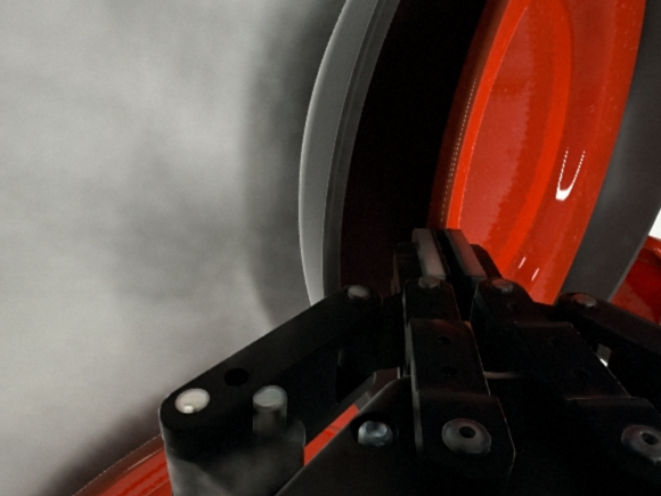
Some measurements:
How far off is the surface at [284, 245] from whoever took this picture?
8.6 in
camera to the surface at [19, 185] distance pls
5.8 in
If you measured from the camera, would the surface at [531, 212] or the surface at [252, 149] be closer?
the surface at [252, 149]
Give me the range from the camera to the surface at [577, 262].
14.2 in
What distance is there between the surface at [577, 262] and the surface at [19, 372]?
13.7 in
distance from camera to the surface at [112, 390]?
7.5 in
